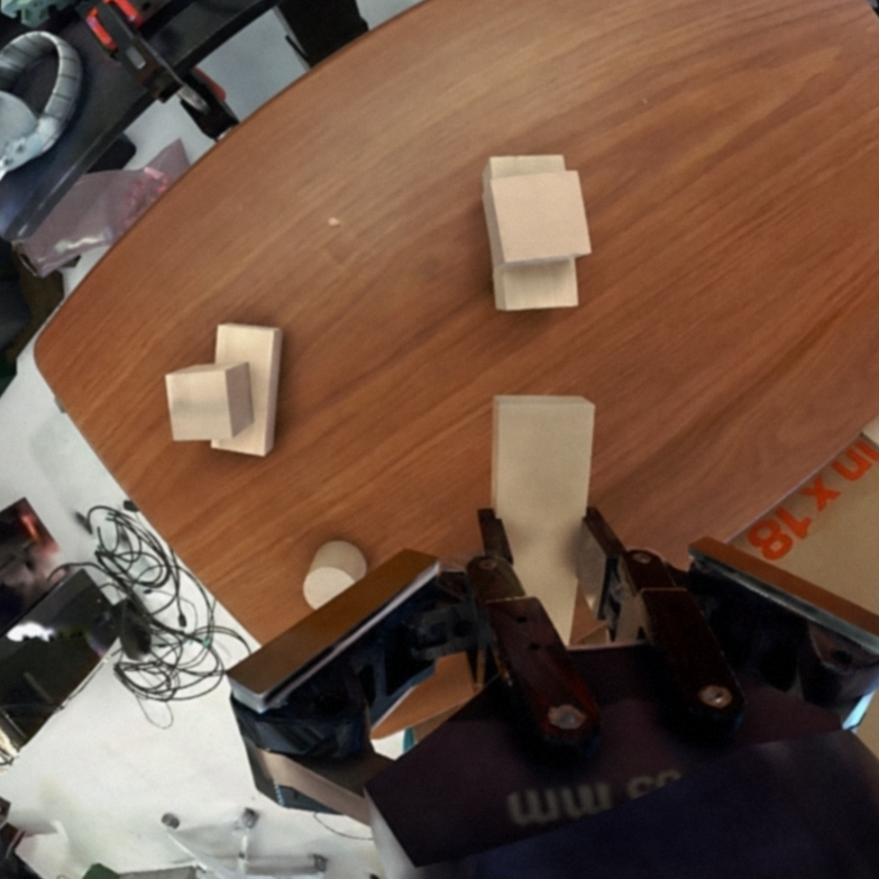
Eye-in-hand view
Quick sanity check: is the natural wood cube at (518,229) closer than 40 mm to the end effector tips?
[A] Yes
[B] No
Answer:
B
